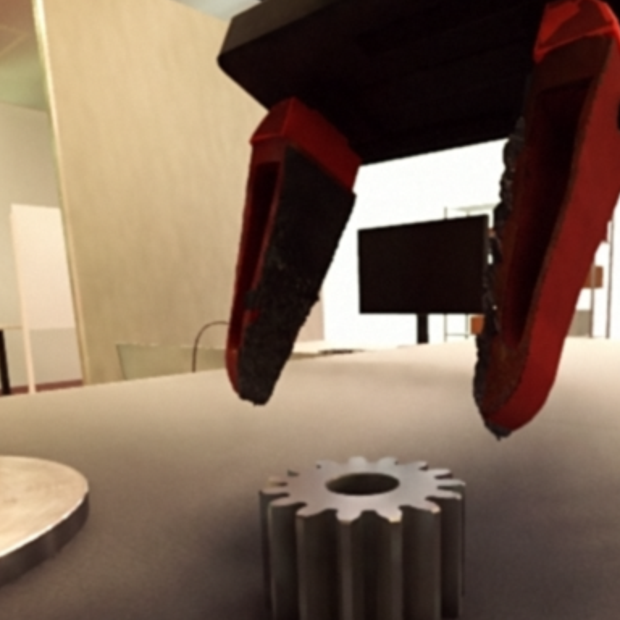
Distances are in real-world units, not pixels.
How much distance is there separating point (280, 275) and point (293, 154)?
29mm

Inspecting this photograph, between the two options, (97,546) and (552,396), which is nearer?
(97,546)

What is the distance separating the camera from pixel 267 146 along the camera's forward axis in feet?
0.511

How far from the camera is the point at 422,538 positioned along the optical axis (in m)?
0.102

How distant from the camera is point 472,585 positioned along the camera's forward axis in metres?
0.121

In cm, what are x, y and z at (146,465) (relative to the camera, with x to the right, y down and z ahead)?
(-6.4, 6.2, 23.4)

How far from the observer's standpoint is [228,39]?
161 mm

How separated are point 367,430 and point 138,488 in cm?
11.5

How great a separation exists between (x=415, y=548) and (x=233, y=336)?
0.069 metres

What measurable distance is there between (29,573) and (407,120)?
14.6 cm

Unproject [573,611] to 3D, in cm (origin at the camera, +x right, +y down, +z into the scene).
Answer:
(5.3, 6.1, 10.7)

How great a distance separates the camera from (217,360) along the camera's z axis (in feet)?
5.995

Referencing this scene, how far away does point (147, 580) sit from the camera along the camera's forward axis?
0.439 feet

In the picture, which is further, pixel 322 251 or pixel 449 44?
pixel 322 251

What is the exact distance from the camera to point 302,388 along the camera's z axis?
425 mm

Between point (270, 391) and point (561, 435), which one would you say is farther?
point (561, 435)

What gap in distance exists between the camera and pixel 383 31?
0.431 feet

